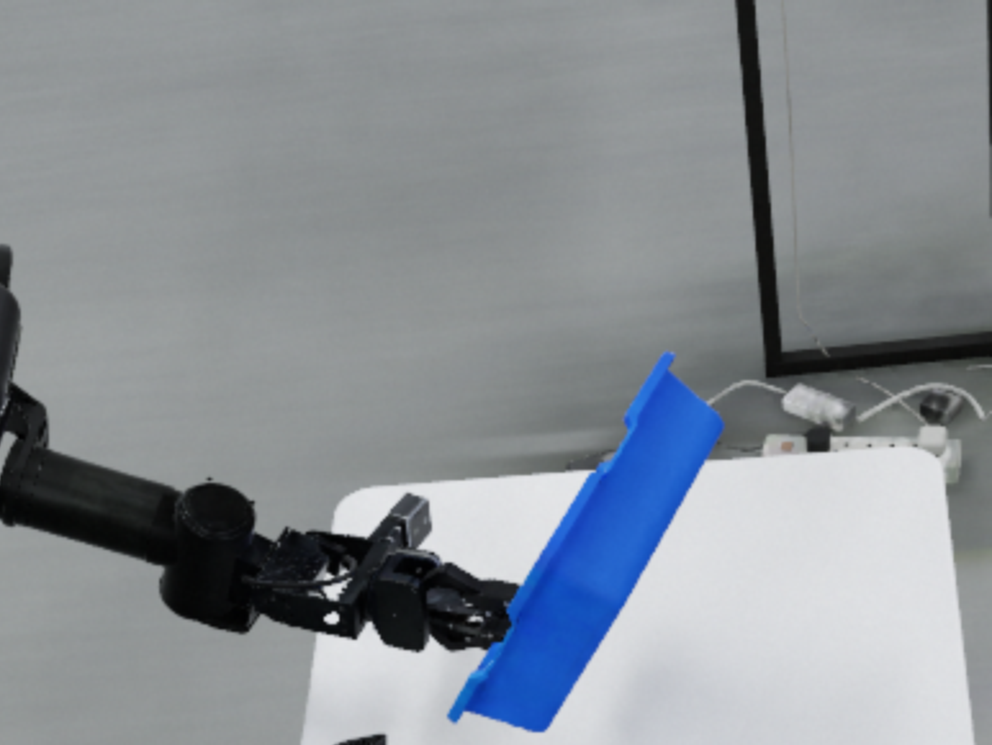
how long is the blue bin at (571, 630)
Report lengths in feet. Tell me briefly.
Maybe 1.1 ft.
How far away from the viewer does the blue bin at (571, 630) sit, in feet? Answer in a sentence.
The blue bin at (571, 630) sits about 8.2 ft away.
What is the true 3D distance from the blue bin at (571, 630) to the white power brick at (828, 407), in feet? Tell me briefly.
Close to 6.0 ft.
